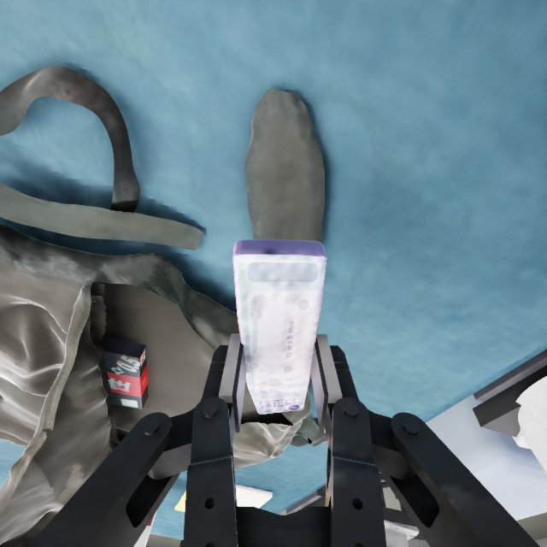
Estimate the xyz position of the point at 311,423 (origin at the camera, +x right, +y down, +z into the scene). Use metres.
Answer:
(0.044, 0.175, 0.347)

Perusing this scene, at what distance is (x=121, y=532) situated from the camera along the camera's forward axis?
0.272ft

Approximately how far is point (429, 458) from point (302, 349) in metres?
0.061

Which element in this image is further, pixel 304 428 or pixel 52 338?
pixel 304 428

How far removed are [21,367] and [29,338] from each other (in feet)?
0.116

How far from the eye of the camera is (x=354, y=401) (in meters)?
0.106

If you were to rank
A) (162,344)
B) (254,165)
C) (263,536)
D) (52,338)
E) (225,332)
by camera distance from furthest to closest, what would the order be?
(162,344) → (52,338) → (225,332) → (254,165) → (263,536)

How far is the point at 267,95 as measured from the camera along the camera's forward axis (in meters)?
0.147

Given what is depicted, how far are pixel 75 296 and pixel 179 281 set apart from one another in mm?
67

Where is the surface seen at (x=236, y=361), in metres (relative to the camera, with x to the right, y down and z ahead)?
(-0.016, 0.037, 0.124)

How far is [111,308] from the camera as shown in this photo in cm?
25.0

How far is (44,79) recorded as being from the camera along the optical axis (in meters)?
0.138

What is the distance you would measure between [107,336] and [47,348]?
4.6 cm

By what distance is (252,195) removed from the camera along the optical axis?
180mm

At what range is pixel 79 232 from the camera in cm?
18.2

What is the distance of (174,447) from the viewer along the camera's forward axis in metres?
0.097

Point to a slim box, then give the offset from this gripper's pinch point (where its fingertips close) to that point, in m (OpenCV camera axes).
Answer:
(280, 349), offset (0.001, -0.006, -0.006)
